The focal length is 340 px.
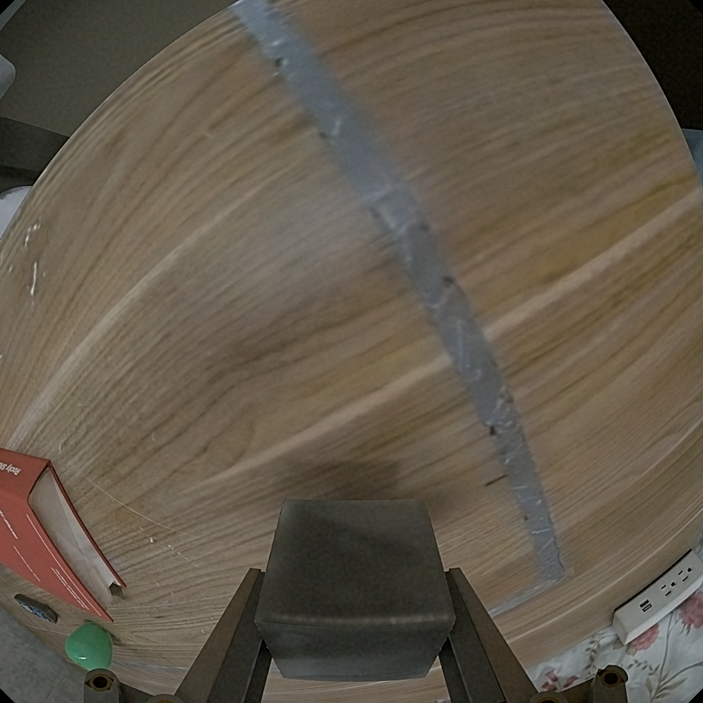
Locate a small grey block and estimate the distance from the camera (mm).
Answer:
(349, 580), 83 mm

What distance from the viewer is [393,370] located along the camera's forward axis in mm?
151

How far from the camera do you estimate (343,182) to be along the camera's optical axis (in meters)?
0.129

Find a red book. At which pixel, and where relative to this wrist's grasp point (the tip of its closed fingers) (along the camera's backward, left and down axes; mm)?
(52, 544), offset (-43, 228, 56)

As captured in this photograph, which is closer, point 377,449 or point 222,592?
point 377,449

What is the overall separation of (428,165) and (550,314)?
0.299 feet

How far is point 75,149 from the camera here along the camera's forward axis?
11.7 centimetres

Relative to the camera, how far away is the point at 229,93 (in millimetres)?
115

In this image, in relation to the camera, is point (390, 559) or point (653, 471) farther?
point (653, 471)

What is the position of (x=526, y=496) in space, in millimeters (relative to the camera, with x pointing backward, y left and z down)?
(-174, -108, 90)

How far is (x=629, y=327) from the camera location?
14.5 centimetres

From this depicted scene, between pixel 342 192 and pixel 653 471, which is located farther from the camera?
pixel 653 471

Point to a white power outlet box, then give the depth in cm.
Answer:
(633, 604), 22.8 cm

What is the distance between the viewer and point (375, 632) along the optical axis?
68 millimetres

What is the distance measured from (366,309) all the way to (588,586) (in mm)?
348

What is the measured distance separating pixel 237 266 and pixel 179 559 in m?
0.214

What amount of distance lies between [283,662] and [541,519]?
0.183 m

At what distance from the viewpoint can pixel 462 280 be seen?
14.0 centimetres

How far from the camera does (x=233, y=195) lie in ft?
0.424

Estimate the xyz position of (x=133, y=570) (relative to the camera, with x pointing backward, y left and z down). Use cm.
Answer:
(-20.3, 18.9, 19.0)
